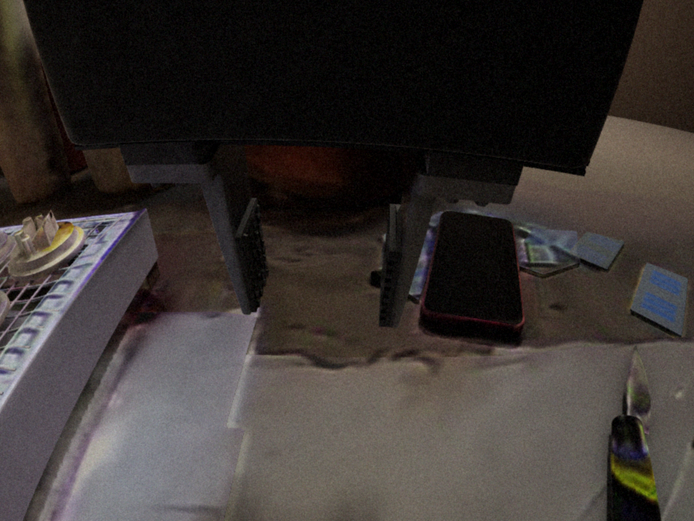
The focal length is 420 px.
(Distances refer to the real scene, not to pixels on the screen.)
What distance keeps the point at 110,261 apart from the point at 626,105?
5.248ft

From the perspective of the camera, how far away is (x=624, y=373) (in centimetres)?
23.7

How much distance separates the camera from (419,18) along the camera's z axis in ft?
0.226

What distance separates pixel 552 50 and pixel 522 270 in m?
0.309

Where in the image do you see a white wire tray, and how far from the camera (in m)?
(37,373), 0.166 m

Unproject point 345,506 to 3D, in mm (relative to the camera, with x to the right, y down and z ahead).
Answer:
(1, 116, 173)

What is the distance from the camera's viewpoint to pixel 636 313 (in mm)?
289

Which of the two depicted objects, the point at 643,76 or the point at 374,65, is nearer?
the point at 374,65

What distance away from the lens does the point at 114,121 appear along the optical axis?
8.8 cm

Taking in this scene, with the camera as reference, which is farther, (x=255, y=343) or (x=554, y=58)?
(x=255, y=343)

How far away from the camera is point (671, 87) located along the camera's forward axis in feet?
3.751

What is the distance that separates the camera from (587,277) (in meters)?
0.341

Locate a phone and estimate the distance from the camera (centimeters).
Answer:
[484, 268], 32.6 centimeters

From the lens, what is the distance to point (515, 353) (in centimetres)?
26.3

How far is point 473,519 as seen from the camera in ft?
0.537

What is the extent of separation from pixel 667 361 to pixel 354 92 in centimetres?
30.8

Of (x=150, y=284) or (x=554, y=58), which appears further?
(x=150, y=284)

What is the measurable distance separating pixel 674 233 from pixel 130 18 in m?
0.593

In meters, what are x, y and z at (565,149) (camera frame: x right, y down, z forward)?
(0.051, -0.026, 0.085)
